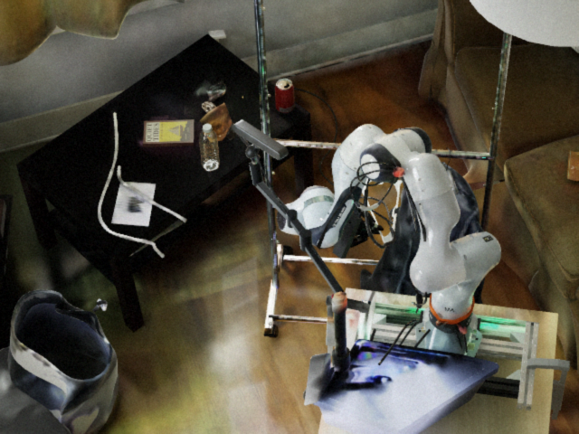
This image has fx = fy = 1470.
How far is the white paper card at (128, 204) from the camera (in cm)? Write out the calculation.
Real span ~ 12.4 cm
Endpoints: (115, 202), (151, 209)
Span in pixels = sqrt((151 - 115)**2 + (209 - 202)**2) = 37 px
Depth = focal length * real span / span in pixels = 1470 * 12.4 / 37 = 492.6 cm
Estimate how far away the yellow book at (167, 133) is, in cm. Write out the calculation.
Real span ~ 17.3 cm
Endpoints: (143, 134), (193, 132)
Span in pixels = sqrt((193 - 143)**2 + (134 - 132)**2) = 50 px
Depth = focal length * real span / span in pixels = 1470 * 17.3 / 50 = 508.6 cm
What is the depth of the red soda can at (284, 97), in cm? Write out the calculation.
Real span ~ 12.4 cm
Endpoints: (284, 78), (284, 113)
Span in pixels = 113 - 78 = 35 px
Depth = focal length * real span / span in pixels = 1470 * 12.4 / 35 = 520.8 cm
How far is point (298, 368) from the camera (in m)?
5.060
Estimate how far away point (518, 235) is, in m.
5.138
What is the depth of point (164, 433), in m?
4.907
